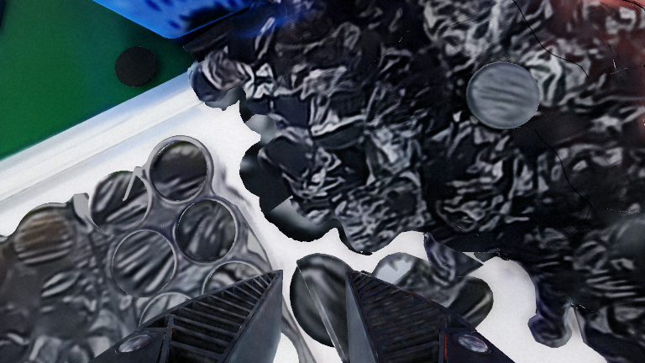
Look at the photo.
[request] is the black disc at (128,63) on the gripper's right side
Return a boolean.
[reply] False
[request] As viewed from the wrist camera, by how much is the black disc at (128,63) above or below the gripper's line? Tell me briefly.
[reply] The black disc at (128,63) is 13.8 cm up.
[request] Would the hand remain short of the black disc at (128,63) following a 2.5 cm forward move along its axis? Return a boolean.
[reply] True
